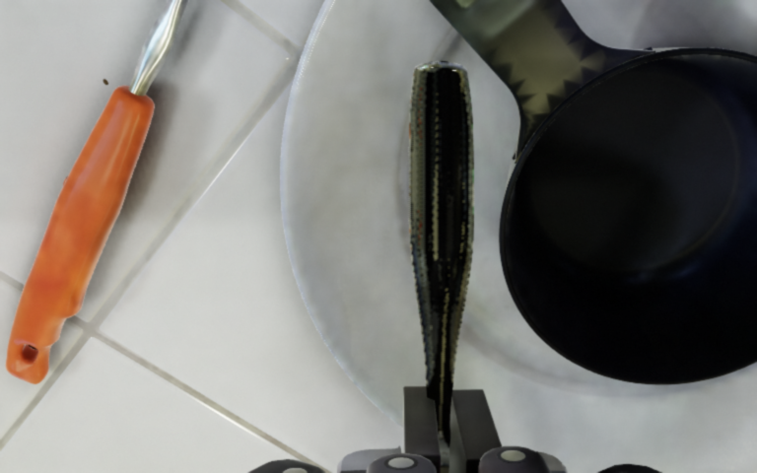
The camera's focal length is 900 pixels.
1. Estimate how much forward motion is left before the fingertips draw even with the fish slice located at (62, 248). [centimeters]
6
2. alignment move for the fish slice in centimeters? Use signs: + is right and down.
(-10, -3)
